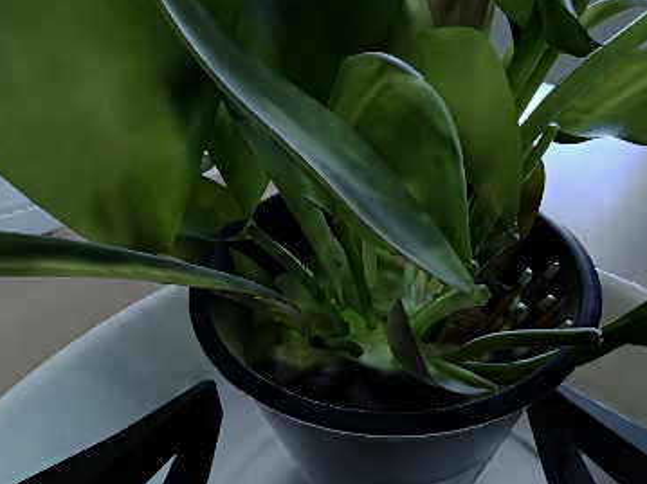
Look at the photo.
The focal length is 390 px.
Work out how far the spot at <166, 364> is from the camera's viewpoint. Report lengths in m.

Approximately 0.181 metres.

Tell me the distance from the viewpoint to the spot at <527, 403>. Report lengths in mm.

Approximately 59 millimetres.

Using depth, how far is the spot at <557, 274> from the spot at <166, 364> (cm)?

Approximately 16.3 centimetres.

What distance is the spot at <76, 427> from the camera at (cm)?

Approximately 15.5 centimetres.

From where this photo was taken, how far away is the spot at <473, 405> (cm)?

Approximately 5.9 centimetres.

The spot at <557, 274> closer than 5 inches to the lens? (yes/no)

Yes.

